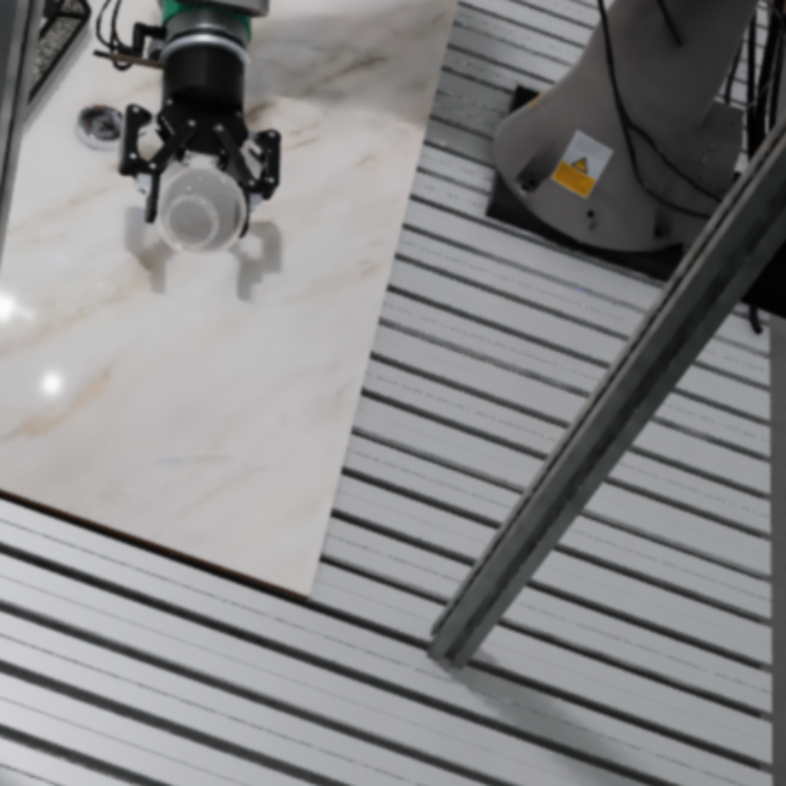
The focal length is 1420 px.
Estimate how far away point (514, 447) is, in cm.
127.2
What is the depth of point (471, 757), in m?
1.051
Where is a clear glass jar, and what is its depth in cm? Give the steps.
Position in the image: (204, 219)
Endpoints: (160, 192), (241, 232)
Apparent size = √((241 − 160)² + (232 − 192)²) = 90 px
Real size ≈ 7.6 cm
Distance from the camera = focal length × real size ÷ apparent size = 1420 × 7.6 ÷ 90 = 119.9 cm
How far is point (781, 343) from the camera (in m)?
2.530
